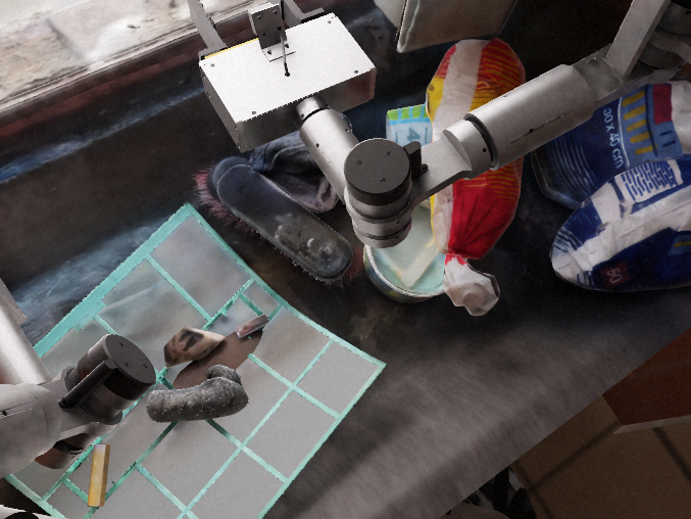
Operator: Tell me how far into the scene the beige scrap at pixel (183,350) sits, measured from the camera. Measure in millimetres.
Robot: 821 mm.
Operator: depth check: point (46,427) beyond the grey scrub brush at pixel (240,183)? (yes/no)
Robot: No.
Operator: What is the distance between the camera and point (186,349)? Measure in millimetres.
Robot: 823 mm.
